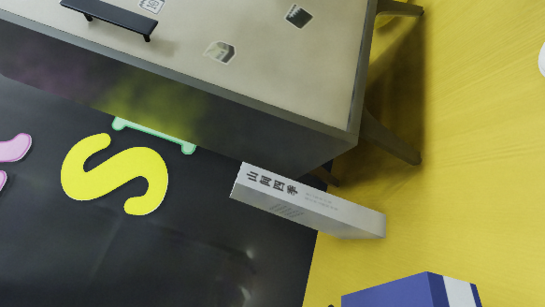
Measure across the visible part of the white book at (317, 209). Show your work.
Actual size ≈ 26.0 cm
Opposite edges: (236, 179), (385, 235)
Size in pixels = √((385 − 236)² + (235 − 179)²) = 159 px
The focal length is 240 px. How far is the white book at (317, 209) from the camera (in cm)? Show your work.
Depth = focal length × actual size ÷ size in pixels = 240 × 26.0 ÷ 159 = 39.2 cm
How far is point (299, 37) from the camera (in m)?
0.41
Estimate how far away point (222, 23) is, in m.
0.40
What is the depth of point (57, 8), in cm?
37.0
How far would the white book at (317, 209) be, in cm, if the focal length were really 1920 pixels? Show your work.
Depth = focal length × actual size ÷ size in pixels = 1920 × 26.0 ÷ 159 = 314.0 cm
